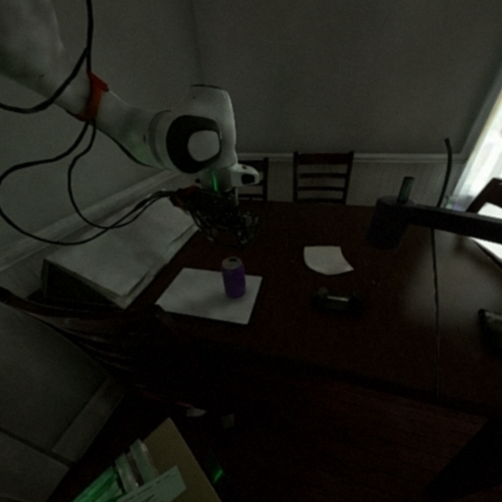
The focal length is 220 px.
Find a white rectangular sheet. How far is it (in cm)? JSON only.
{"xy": [208, 296], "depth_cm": 68.7}
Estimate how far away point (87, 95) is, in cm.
31.6
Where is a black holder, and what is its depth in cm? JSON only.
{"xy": [357, 298], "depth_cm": 59.7}
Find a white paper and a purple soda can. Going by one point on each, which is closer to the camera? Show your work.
White paper: pixel (328, 261), depth: about 81.1 cm
Purple soda can: pixel (231, 280), depth: about 61.9 cm
Depths: 61.9 < 81.1
Answer: purple soda can
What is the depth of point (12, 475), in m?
0.750
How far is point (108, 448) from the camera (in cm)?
99.5
